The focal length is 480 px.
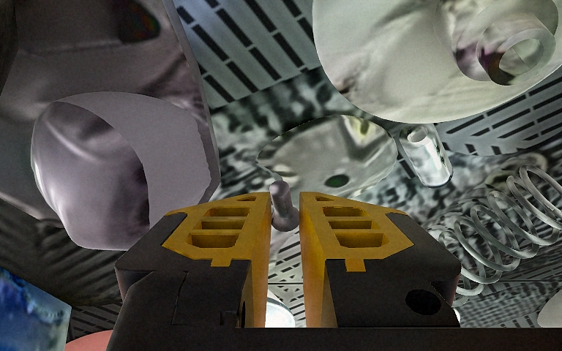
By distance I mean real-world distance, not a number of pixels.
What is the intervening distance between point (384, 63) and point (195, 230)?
138mm

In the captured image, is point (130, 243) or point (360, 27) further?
point (130, 243)

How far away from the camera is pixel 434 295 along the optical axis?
0.084m

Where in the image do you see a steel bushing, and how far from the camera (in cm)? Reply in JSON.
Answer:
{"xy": [432, 174], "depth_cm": 33.0}

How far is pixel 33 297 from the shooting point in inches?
15.57

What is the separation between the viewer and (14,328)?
0.367 m

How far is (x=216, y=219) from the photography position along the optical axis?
119 millimetres

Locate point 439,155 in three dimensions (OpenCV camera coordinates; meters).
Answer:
(0.104, -0.013, 0.319)

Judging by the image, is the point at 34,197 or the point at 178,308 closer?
the point at 178,308

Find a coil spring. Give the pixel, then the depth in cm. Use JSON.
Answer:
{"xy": [490, 240], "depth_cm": 36.8}

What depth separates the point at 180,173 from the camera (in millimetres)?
270

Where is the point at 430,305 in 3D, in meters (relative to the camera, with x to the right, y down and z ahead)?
(0.026, 0.023, 0.086)

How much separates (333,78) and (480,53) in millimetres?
65

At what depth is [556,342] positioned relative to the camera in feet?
0.228

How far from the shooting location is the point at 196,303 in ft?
0.249

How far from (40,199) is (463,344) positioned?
0.282 meters

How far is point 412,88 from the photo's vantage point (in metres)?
0.228

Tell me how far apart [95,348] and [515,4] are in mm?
476

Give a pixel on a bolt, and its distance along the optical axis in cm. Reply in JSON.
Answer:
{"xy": [284, 219], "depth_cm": 15.2}

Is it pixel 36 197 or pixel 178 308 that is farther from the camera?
pixel 36 197
